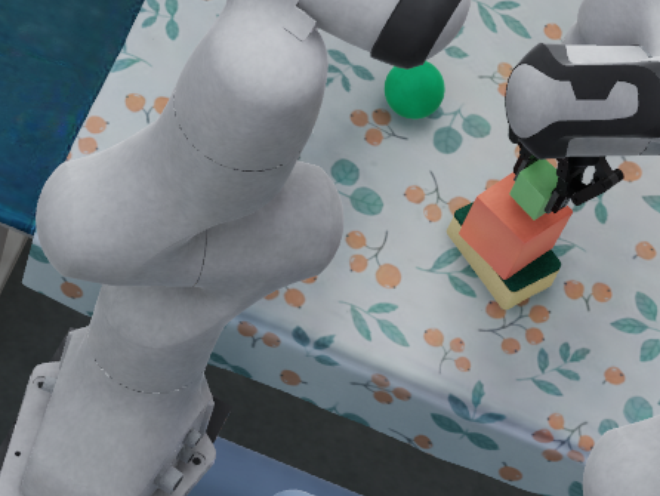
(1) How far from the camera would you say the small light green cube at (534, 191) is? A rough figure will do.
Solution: 2.6 m.
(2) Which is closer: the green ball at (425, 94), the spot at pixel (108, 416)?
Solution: Looks like the spot at pixel (108, 416).
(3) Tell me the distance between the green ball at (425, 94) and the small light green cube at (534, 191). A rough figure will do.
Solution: Close to 0.2 m.
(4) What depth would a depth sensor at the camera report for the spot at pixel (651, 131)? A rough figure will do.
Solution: Somewhere near 2.2 m.
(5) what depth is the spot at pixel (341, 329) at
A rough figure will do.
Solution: Somewhere near 2.6 m.
